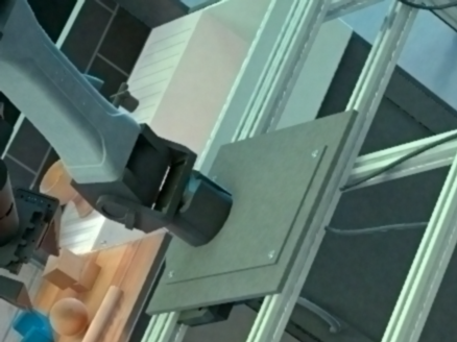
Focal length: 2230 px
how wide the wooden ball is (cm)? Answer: 4
